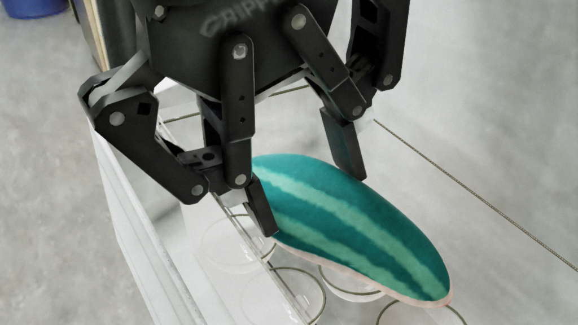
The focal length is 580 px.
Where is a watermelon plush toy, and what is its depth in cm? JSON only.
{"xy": [389, 252], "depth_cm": 25.6}
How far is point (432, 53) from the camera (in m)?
0.309
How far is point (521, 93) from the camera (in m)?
0.263
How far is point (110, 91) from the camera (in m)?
0.202
